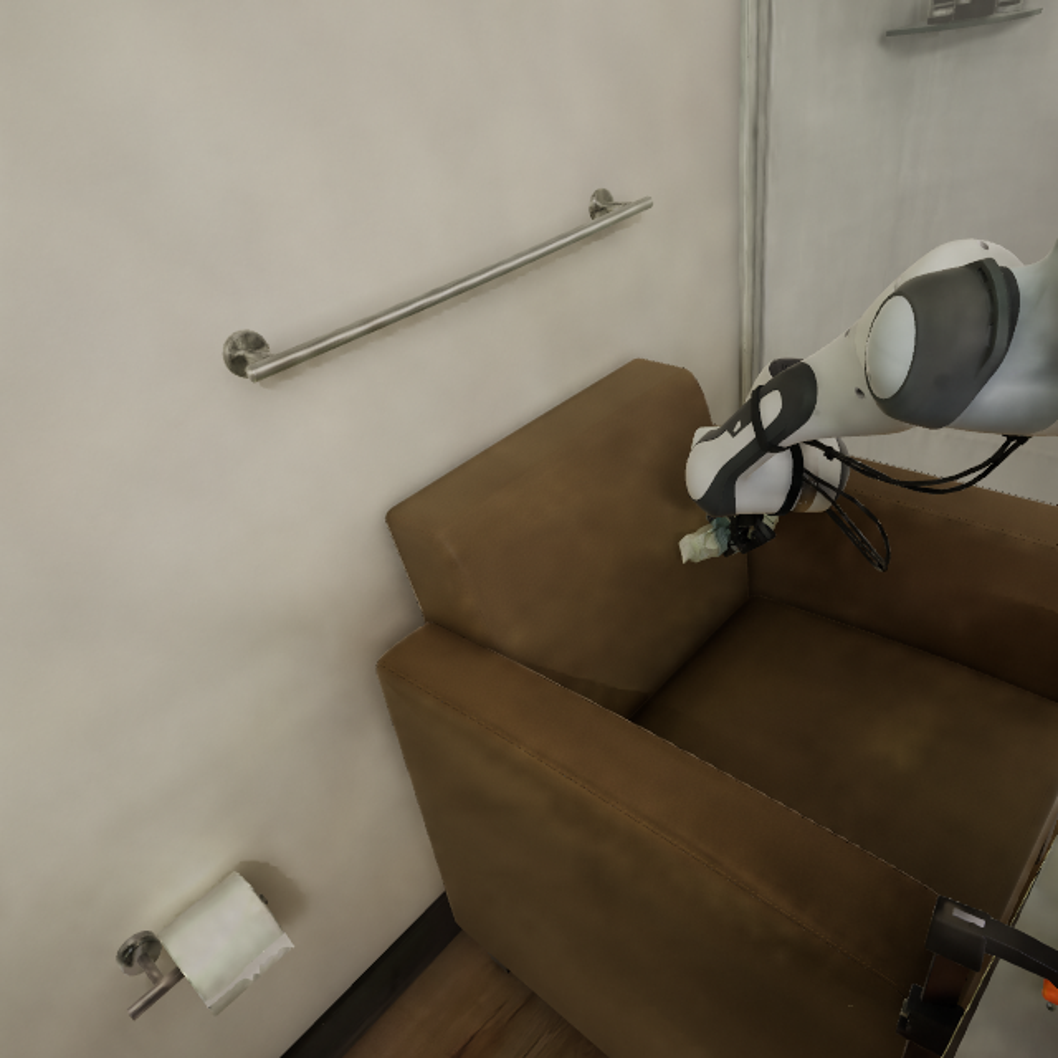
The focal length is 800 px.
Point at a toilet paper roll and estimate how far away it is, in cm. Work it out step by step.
Location: (217, 964)
Edge pixels: (194, 904), (256, 980)
Size in pixels = sqrt((256 - 194)**2 + (980 - 904)**2) = 98 px
True size ~ 11.7 cm
Distance from the camera = focal length * true size / size in pixels = 800 * 11.7 / 98 = 95.5 cm
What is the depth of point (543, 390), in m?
1.23
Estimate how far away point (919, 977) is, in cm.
64.5
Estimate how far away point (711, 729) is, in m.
1.19
